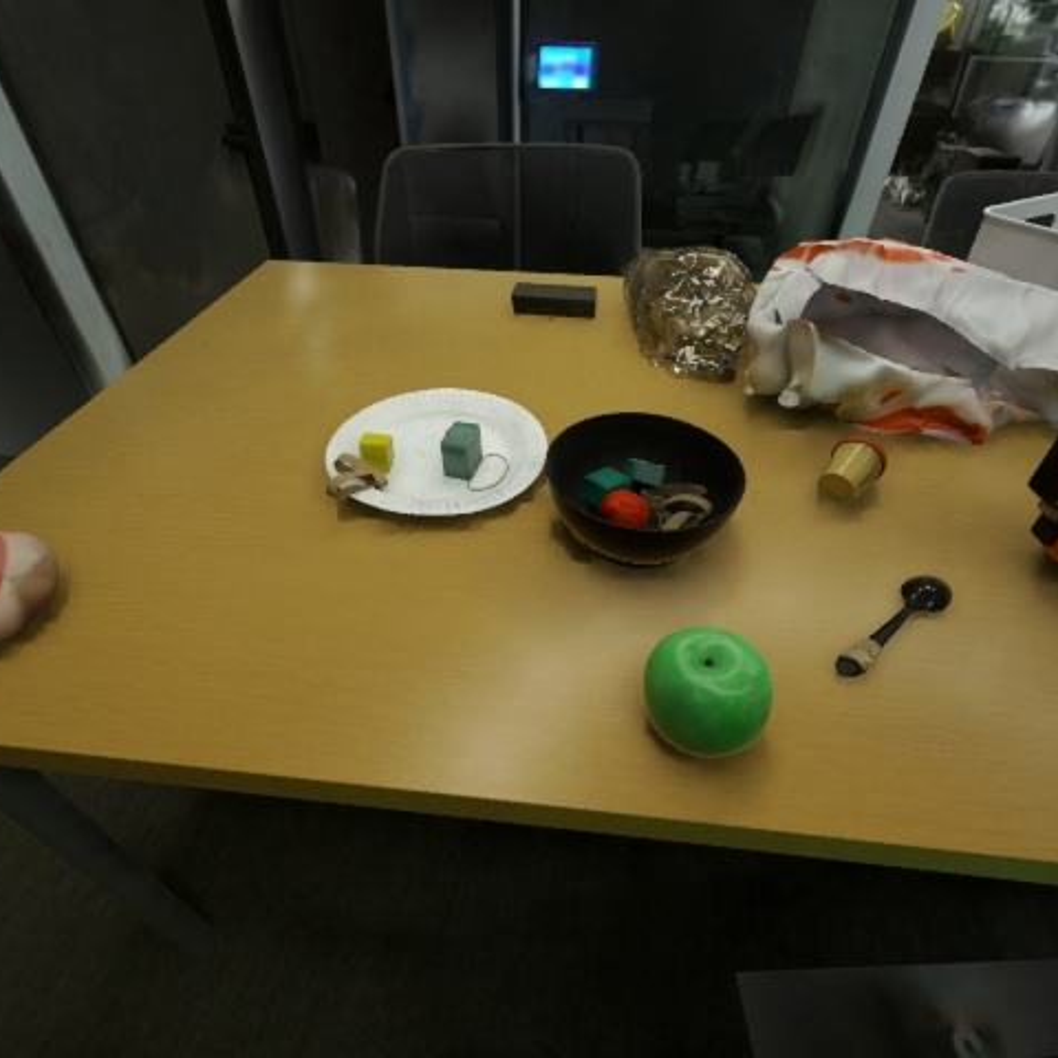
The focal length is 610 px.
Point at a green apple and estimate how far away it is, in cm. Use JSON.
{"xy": [726, 686], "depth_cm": 36.0}
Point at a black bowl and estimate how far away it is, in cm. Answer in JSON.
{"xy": [682, 450], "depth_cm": 58.8}
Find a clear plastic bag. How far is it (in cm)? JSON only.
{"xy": [668, 309], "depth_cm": 78.1}
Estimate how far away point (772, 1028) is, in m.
0.406
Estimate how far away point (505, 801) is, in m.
0.378
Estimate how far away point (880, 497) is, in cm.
60.3
